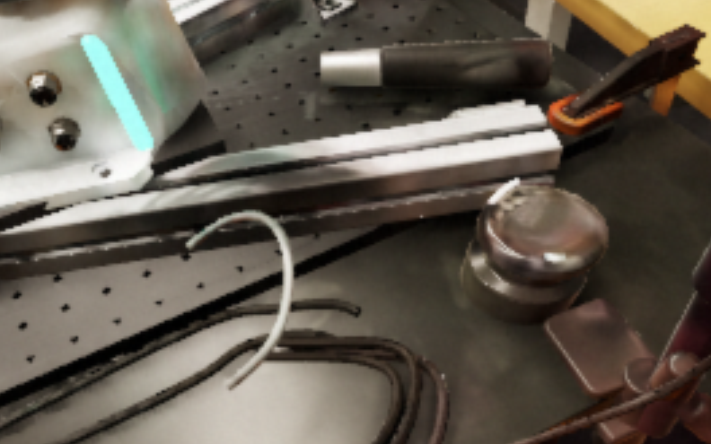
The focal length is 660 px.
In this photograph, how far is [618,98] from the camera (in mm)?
446

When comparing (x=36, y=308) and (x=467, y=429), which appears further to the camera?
(x=36, y=308)

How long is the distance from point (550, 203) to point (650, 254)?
8.4 cm

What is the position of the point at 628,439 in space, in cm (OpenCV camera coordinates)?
(13.2, 10.8, 34.2)

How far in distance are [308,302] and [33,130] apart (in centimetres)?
18.0

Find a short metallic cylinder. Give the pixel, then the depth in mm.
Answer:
(510, 281), 342 mm

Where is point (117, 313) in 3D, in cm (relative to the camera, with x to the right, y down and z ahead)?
(-13.5, 5.2, 35.7)

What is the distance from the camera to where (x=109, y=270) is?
0.379 m

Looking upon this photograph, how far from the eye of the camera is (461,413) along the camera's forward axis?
32.4 cm

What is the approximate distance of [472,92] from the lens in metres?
0.477

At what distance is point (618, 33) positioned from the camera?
0.576 metres

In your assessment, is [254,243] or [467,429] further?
[254,243]

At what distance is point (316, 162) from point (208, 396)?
5.78 inches

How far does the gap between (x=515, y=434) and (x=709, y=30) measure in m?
0.386

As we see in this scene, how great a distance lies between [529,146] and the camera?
374 mm

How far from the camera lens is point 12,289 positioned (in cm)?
37.2

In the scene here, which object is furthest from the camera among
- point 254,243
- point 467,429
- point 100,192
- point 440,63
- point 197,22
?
point 197,22

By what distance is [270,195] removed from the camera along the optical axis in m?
0.361
